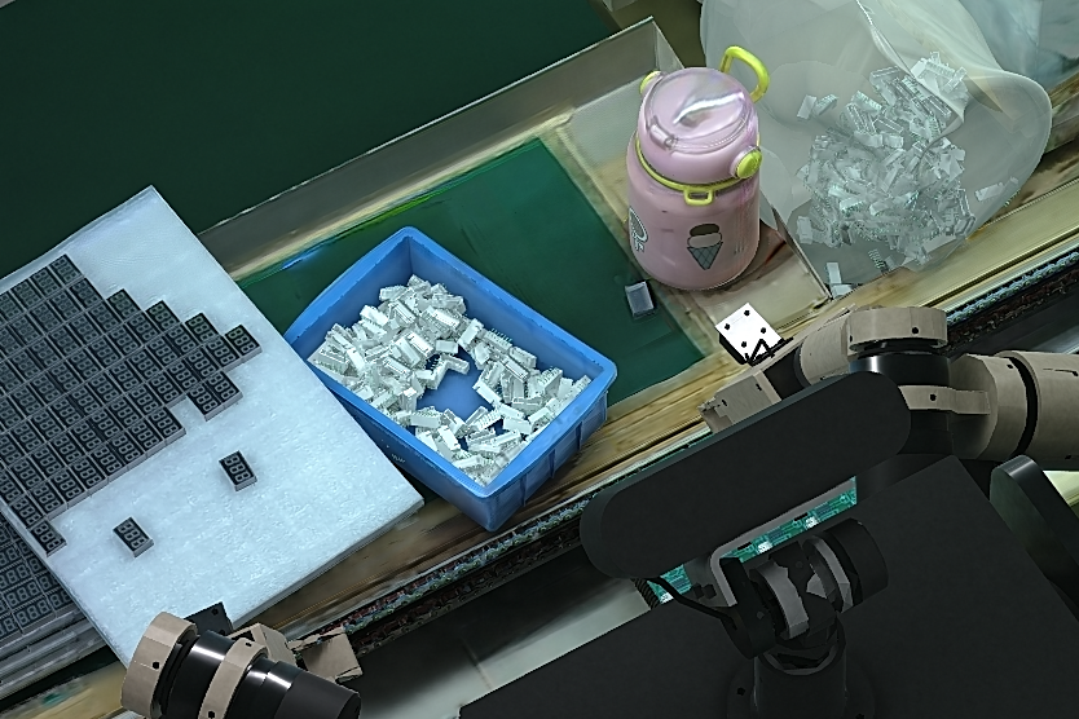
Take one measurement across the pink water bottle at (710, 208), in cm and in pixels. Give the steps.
Real size ≈ 8.8 cm
Opposite edges: (628, 208), (759, 208)
Size in pixels = 759 - 628 = 131 px
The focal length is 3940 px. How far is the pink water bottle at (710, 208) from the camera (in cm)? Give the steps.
Distance from the camera = focal length × real size / size in pixels = 3940 × 8.8 / 131 = 264.7 cm
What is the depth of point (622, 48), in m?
2.764
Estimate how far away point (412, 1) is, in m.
3.791
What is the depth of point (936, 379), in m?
2.235
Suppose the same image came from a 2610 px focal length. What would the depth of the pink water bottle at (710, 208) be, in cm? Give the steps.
Distance from the camera = focal length × real size / size in pixels = 2610 × 8.8 / 131 = 175.3 cm
